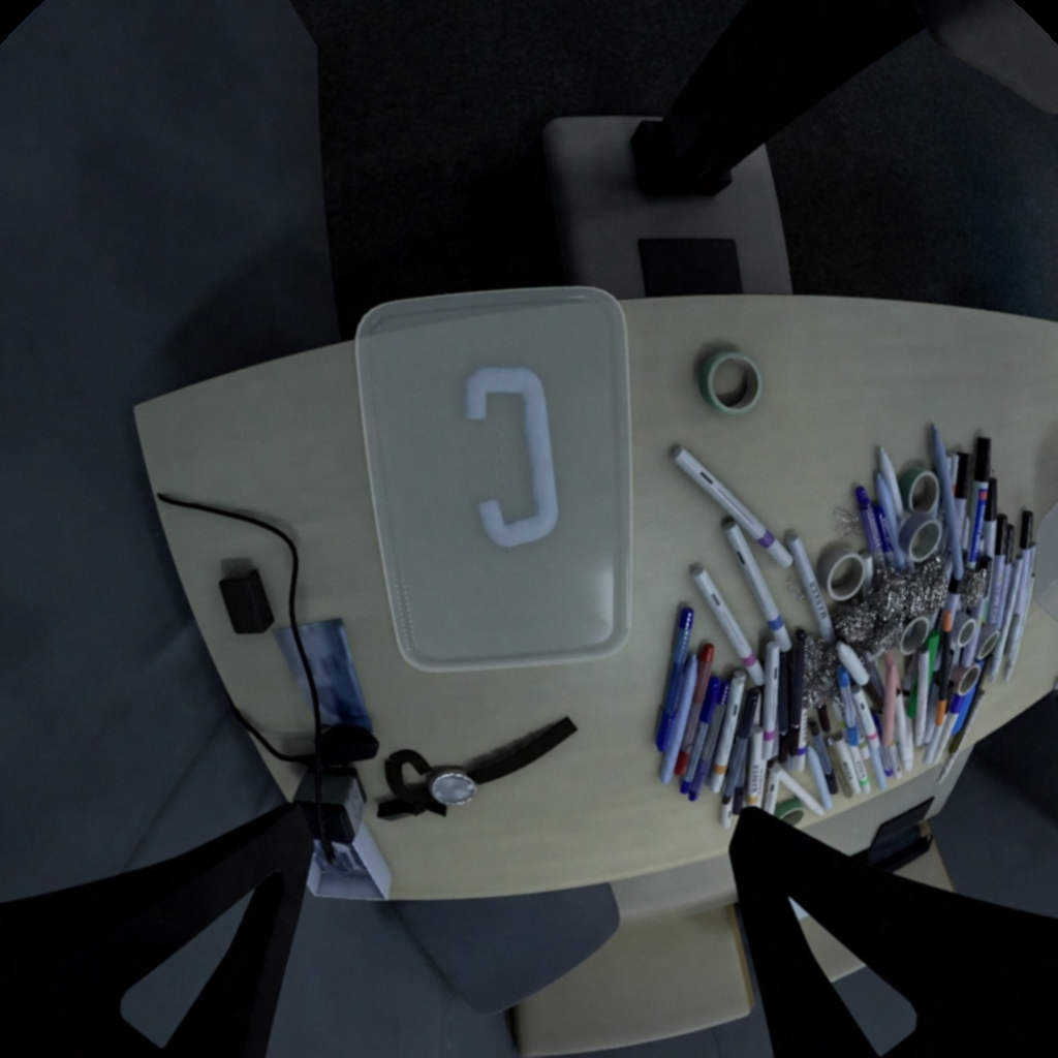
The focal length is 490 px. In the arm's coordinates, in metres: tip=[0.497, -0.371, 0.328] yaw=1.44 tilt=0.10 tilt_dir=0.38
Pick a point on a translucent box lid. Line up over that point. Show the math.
Translucent box lid: pixel (547, 418)
Going straight down, the gripper lands at: (506, 503)
Error right in the picture ≈ 0.027 m
Error up in the picture ≈ 0.058 m
Picture right, in the arm's axes = (cos(yaw), sin(yaw)) = (cos(1.44), sin(1.44)) = (0.130, 0.991)
Picture up, in the arm's axes = (-sin(yaw), cos(yaw)) = (-0.991, 0.130)
Move = error right * picture right + error up * picture up = 0.027 * (0.130, 0.991) + 0.058 * (-0.991, 0.130) = (-0.054, 0.034) m
Goal = tip + move = (0.497, -0.371) + (-0.054, 0.034) = (0.443, -0.337) m
Distance to move = sqrt((-0.054)^2 + 0.034^2) = 0.064 m
Lined up to begin with (within 0.02 m)? 0.064 >= 0.02, so no
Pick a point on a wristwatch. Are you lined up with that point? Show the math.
Wristwatch: pixel (444, 785)
Going straight down, the gripper lands at: (506, 503)
Error right in the picture ≈ -0.063 m
Error up in the picture ≈ -0.258 m
Picture right, in the arm's axes = (cos(yaw), sin(yaw)) = (cos(1.44), sin(1.44)) = (0.130, 0.991)
Picture up, in the arm's axes = (-sin(yaw), cos(yaw)) = (-0.991, 0.130)
Move = error right * picture right + error up * picture up = -0.063 * (0.130, 0.991) + (-0.258) * (-0.991, 0.130) = (0.247, -0.096) m
Goal = tip + move = (0.497, -0.371) + (0.247, -0.096) = (0.744, -0.467) m
Distance to move = sqrt(0.247^2 + (-0.096)^2) = 0.265 m
Lined up (within 0.02 m)? 0.265 >= 0.02, so no
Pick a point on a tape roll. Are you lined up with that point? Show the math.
Tape roll: pixel (856, 563)
Going straight down, the gripper lands at: (506, 503)
Error right in the picture ≈ 0.300 m
Error up in the picture ≈ -0.053 m
Picture right, in the arm's axes = (cos(yaw), sin(yaw)) = (cos(1.44), sin(1.44)) = (0.130, 0.991)
Picture up, in the arm's axes = (-sin(yaw), cos(yaw)) = (-0.991, 0.130)
Move = error right * picture right + error up * picture up = 0.300 * (0.130, 0.991) + (-0.053) * (-0.991, 0.130) = (0.092, 0.290) m
Goal = tip + move = (0.497, -0.371) + (0.092, 0.290) = (0.589, -0.081) m
Distance to move = sqrt(0.092^2 + 0.290^2) = 0.304 m
Lined up (within 0.02 m)? 0.304 >= 0.02, so no
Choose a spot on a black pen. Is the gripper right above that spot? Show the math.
Black pen: pixel (799, 665)
Going straight down, the gripper lands at: (506, 503)
Error right in the picture ≈ 0.245 m
Error up in the picture ≈ -0.138 m
Picture right, in the arm's axes = (cos(yaw), sin(yaw)) = (cos(1.44), sin(1.44)) = (0.130, 0.991)
Picture up, in the arm's axes = (-sin(yaw), cos(yaw)) = (-0.991, 0.130)
Move = error right * picture right + error up * picture up = 0.245 * (0.130, 0.991) + (-0.138) * (-0.991, 0.130) = (0.169, 0.225) m
Goal = tip + move = (0.497, -0.371) + (0.169, 0.225) = (0.666, -0.146) m
Distance to move = sqrt(0.169^2 + 0.225^2) = 0.281 m
Lined up (within 0.02 m)? 0.281 >= 0.02, so no
